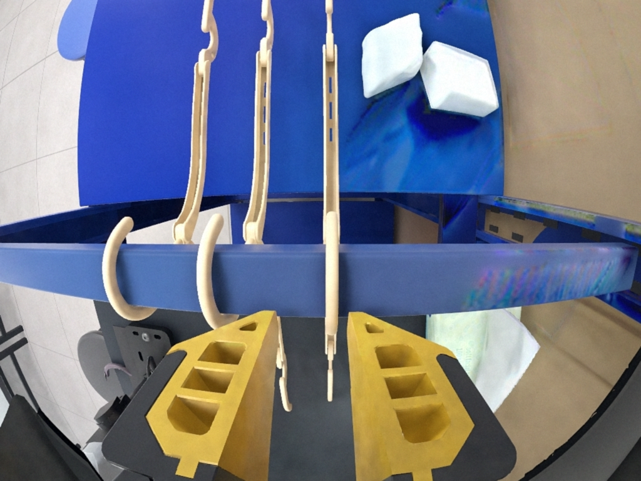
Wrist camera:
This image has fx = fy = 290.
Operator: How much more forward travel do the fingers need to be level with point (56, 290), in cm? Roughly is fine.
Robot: Around 1 centimeter to go.
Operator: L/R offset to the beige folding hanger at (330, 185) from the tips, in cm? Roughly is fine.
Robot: Approximately 1 centimeter to the right.
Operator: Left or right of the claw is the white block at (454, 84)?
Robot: Right, I think.
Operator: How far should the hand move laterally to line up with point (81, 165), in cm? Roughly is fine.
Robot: Should be 30 centimeters to the left.
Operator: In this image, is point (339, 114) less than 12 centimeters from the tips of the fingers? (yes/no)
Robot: No.
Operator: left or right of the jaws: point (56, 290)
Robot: That's left.
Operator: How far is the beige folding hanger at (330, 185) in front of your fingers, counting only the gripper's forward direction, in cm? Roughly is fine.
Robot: Estimated 11 centimeters.
